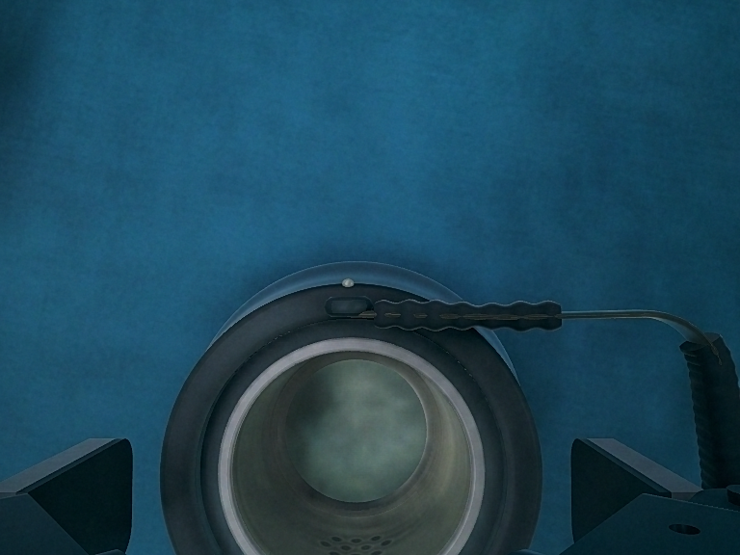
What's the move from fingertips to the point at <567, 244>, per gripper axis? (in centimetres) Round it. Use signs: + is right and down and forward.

[6, -5, 6]

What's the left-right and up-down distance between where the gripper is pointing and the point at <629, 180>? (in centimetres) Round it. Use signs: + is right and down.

[8, -7]

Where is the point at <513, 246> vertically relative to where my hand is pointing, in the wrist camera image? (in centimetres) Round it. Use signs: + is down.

-5

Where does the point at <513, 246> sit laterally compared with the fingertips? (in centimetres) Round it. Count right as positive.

5

